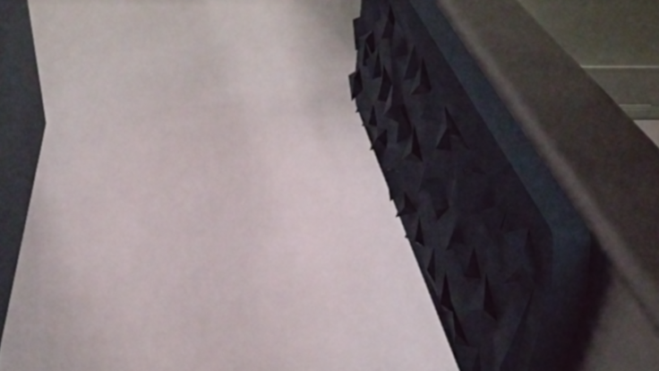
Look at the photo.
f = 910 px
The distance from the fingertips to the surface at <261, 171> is 3 inches.
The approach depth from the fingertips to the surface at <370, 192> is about 2 inches.
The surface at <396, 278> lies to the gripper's right.
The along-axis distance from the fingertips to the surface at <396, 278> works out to 2 inches.
